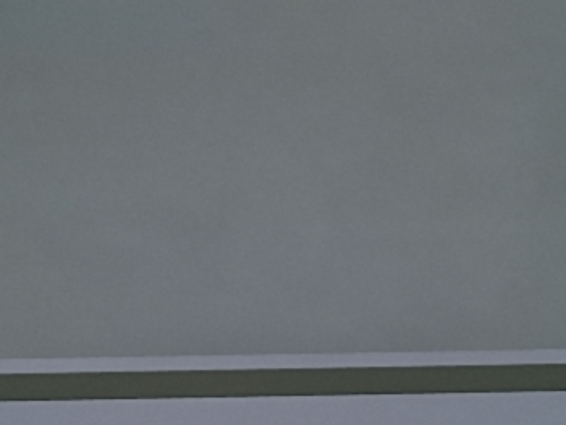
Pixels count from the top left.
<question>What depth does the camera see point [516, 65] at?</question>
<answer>Depth: 0.138 m.</answer>
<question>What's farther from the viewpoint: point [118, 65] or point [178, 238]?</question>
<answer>point [178, 238]</answer>
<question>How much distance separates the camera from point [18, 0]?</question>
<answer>Depth: 0.130 m.</answer>
